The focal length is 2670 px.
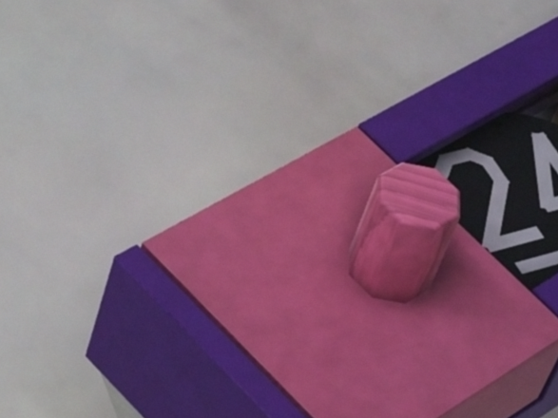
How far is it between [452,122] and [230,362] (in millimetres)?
84

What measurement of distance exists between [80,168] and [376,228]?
0.168m

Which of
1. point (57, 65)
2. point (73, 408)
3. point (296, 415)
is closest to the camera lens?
point (296, 415)

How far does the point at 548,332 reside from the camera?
51.4 centimetres

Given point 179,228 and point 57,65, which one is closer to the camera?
point 179,228

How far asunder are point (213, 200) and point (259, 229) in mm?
133

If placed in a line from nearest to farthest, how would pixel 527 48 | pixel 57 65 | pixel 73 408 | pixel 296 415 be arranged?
pixel 296 415
pixel 527 48
pixel 73 408
pixel 57 65

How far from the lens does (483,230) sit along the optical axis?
538 mm

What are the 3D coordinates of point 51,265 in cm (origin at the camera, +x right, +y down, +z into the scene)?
(-5.5, 1.4, 64.1)

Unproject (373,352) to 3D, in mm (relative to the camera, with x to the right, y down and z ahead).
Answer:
(18, 27, 500)

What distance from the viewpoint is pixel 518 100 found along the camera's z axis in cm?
55.7

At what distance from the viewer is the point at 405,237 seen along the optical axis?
495 mm

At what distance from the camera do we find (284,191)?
0.522m

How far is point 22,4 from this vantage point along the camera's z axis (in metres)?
0.674

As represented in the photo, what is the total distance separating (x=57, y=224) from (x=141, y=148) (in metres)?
0.028

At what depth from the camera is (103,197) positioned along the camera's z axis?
2.127ft

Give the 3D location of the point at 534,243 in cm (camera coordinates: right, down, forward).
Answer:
(5.2, 0.7, 53.9)

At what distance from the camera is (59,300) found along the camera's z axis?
637mm

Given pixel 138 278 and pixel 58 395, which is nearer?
pixel 138 278

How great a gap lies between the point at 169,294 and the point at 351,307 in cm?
3.5

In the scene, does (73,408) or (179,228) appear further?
(73,408)

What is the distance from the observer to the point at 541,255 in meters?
0.537

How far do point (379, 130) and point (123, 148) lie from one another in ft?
0.421
